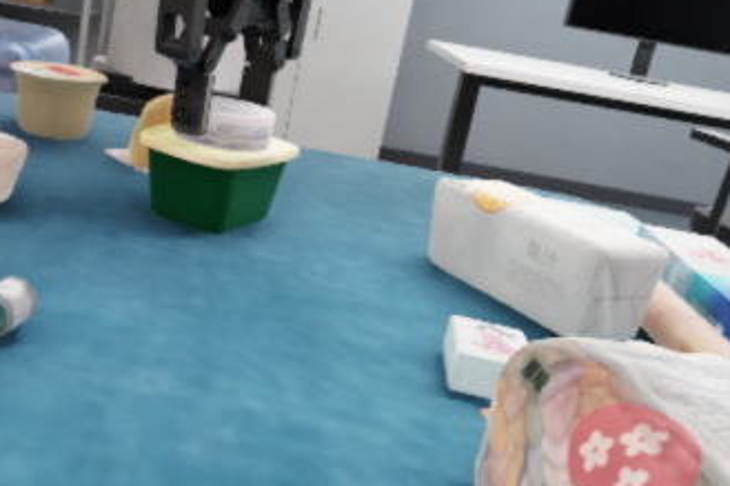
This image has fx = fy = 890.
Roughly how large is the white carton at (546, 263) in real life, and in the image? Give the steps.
Real size ≈ 13.2 cm
Edges: (433, 217), (647, 305)
Apparent size = √((647 − 433)² + (305 − 217)²) = 231 px
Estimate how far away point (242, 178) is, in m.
0.535
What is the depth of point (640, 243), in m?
0.474
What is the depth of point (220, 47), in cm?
51.3
